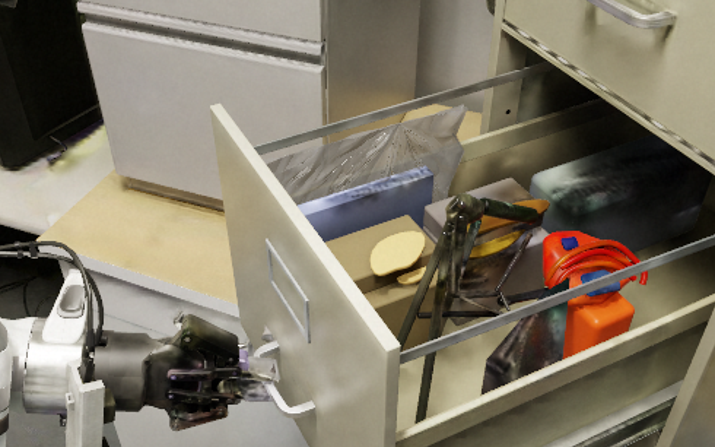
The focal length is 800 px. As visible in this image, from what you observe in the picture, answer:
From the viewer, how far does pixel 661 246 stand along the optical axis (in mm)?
1051

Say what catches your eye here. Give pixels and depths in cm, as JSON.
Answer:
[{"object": "small tripod", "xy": [458, 218], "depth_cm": 73.4}]

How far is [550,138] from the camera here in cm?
100.4

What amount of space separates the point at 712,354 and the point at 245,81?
69.0 cm

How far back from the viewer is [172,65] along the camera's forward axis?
45.03 inches

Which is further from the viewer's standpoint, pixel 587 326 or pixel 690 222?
pixel 690 222

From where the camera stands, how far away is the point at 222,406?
775mm

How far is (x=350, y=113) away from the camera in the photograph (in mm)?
1229

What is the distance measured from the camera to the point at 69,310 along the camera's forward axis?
27.87 inches

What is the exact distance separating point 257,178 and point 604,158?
0.502 meters

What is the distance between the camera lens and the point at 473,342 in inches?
36.21

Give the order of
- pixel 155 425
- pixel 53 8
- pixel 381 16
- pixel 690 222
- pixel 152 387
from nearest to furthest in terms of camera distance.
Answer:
pixel 152 387 < pixel 690 222 < pixel 381 16 < pixel 155 425 < pixel 53 8

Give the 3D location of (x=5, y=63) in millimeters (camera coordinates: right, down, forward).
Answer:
(-721, -327, 1619)

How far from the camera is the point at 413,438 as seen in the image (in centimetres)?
62.9

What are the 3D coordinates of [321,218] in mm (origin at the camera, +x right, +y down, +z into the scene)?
(-39, -5, 861)

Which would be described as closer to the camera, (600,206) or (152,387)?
(152,387)

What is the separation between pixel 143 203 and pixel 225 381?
25.28 inches

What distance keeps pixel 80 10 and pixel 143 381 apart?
2.149 ft
